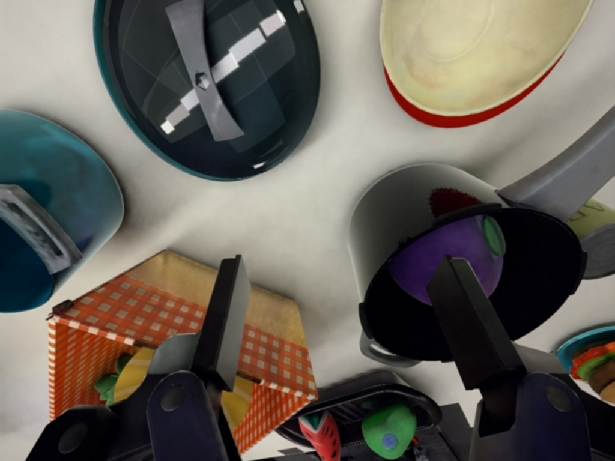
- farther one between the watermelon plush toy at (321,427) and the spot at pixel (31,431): spot at pixel (31,431)
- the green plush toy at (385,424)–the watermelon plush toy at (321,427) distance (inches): 3.5
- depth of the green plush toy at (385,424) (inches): 13.9
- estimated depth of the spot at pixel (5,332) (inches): 13.1
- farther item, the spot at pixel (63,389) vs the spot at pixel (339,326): spot at pixel (339,326)
